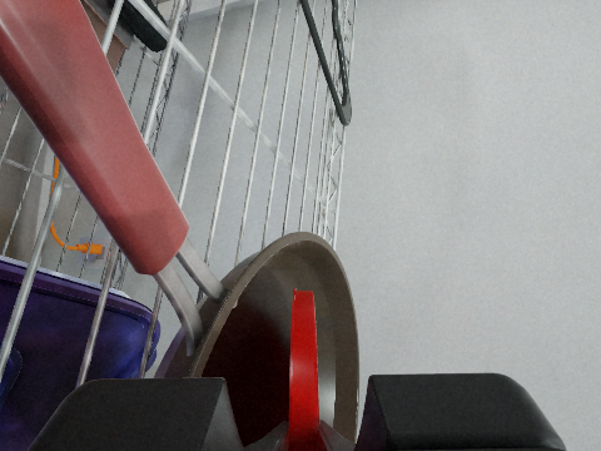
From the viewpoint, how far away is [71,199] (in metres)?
1.013

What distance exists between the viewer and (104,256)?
903mm

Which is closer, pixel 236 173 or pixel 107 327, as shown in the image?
pixel 107 327

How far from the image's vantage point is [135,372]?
0.380m

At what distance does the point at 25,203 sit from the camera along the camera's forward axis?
1.036 metres

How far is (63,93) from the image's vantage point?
0.092 m

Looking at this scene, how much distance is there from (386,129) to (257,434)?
580mm

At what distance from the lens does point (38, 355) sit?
0.302 meters

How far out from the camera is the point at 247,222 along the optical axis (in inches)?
31.06

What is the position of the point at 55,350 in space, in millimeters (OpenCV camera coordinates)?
(-200, 102, 312)

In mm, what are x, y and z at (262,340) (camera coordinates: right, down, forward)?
(-26, 78, 258)

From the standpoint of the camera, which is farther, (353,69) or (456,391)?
(353,69)

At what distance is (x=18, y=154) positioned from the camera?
3.442 feet

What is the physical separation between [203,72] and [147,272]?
0.138m

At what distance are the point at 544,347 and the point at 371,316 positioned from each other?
0.262 meters

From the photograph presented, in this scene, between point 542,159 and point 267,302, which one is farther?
point 542,159

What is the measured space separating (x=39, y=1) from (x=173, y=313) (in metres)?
0.814

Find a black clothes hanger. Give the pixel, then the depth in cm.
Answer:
(336, 24), 41.2 cm
